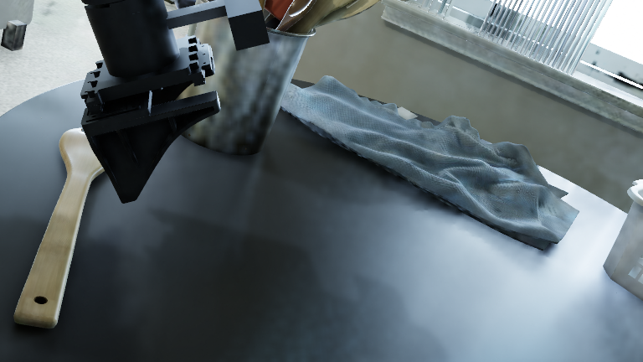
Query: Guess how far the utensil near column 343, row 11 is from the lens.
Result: 746 millimetres
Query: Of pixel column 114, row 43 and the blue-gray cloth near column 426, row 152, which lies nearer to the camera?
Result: pixel column 114, row 43
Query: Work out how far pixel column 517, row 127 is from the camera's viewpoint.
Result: 1460 millimetres
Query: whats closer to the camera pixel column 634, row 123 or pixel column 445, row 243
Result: pixel column 445, row 243
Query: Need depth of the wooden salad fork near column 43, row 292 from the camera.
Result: 452 millimetres
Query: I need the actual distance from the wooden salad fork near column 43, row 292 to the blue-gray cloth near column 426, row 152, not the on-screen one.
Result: 633 millimetres
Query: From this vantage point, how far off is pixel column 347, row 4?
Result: 746 millimetres
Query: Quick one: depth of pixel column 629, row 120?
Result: 1374 millimetres
